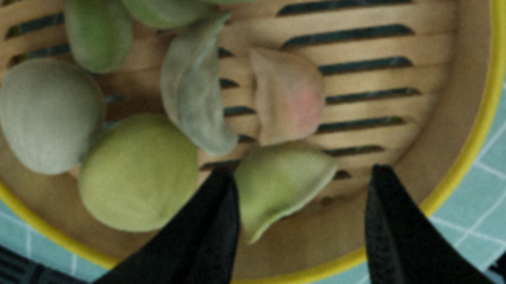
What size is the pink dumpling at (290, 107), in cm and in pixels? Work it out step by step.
Physical span ≈ 3.4 cm
Edges: (285, 52), (294, 139)
Apparent span = √((294 − 285)² + (139 − 52)²) = 87 px
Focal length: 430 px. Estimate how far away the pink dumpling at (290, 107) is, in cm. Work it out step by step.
Distance from the camera = focal length × physical span ÷ apparent span = 430 × 3.4 ÷ 87 = 16.8 cm
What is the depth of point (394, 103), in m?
0.180
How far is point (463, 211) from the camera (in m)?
0.254
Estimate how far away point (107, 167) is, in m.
0.142
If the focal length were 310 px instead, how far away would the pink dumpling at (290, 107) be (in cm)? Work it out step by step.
Distance from the camera = focal length × physical span ÷ apparent span = 310 × 3.4 ÷ 87 = 12.1 cm
